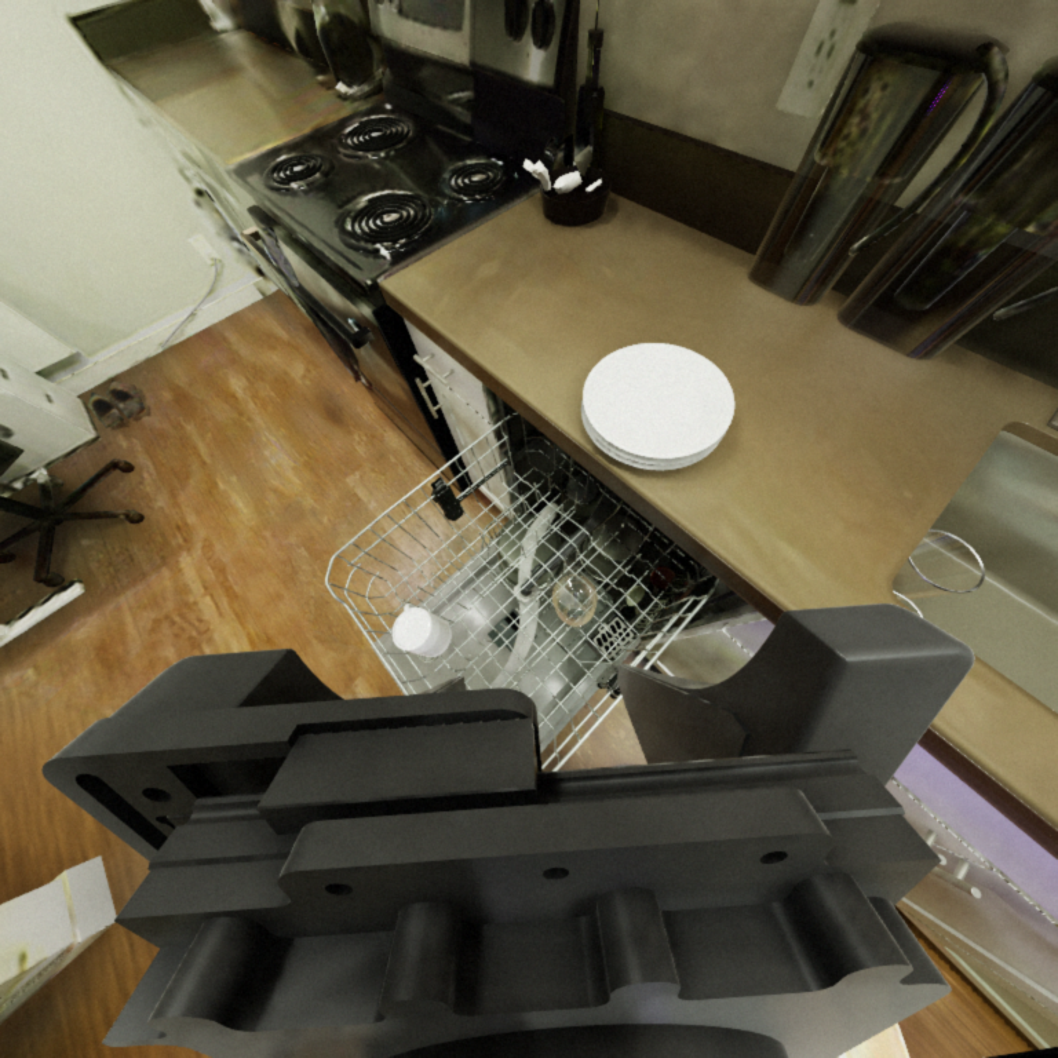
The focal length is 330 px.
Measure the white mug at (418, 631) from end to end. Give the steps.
True size ≈ 11.7 cm
Opposite edges: (395, 620), (447, 646)
Size in the image = √((447 − 395)² + (646 − 620)²) = 58 px
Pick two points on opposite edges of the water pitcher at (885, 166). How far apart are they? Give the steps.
True size ≈ 17.3 cm
Opposite edges: (814, 132), (937, 191)
Size in the image = √((937 − 814)² + (191 − 132)²) = 136 px
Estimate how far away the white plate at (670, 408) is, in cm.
44.4
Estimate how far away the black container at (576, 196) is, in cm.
71.9
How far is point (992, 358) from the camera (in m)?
0.50
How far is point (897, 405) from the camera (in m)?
0.48
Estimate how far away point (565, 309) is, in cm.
60.4
